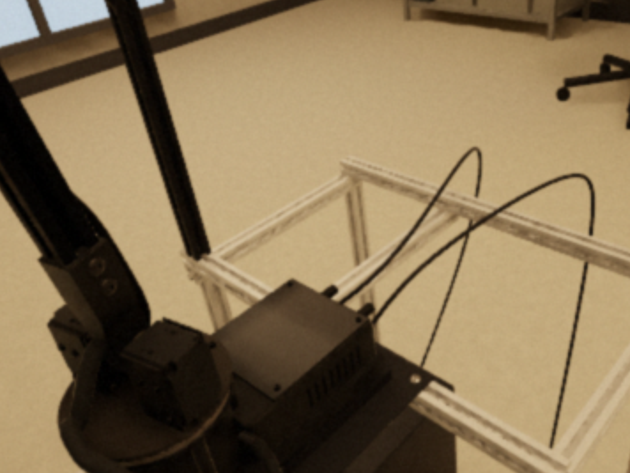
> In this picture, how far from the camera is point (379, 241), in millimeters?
approximately 1793 millimeters
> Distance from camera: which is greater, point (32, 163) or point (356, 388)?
point (356, 388)
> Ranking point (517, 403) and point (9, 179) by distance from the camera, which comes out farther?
point (517, 403)
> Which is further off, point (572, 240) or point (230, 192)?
point (230, 192)
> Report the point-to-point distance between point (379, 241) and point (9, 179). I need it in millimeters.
approximately 1557 millimeters
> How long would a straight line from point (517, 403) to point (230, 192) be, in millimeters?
approximately 1294 millimeters
